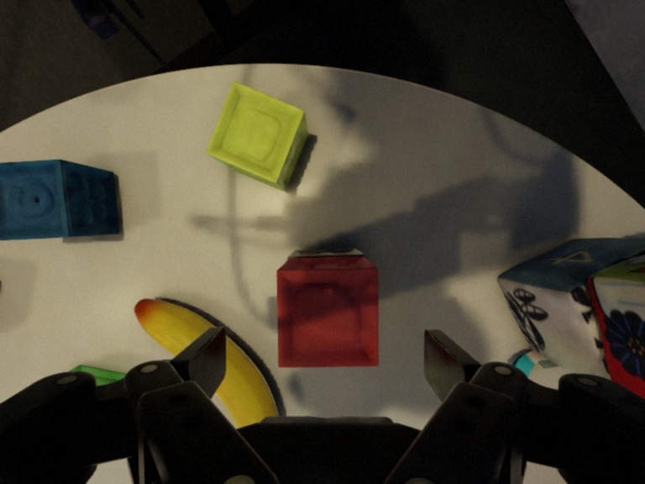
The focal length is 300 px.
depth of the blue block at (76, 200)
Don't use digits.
Two hundred twenty-one millimetres
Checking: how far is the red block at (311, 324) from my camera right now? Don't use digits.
One hundred fifty-eight millimetres
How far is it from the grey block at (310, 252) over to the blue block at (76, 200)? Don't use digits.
One hundred eighty-two millimetres
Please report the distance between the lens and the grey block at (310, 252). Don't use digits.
Two hundred fifty-eight millimetres
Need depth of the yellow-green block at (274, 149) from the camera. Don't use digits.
Two hundred ten millimetres
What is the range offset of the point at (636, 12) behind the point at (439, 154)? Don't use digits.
Five hundred fifty-one millimetres
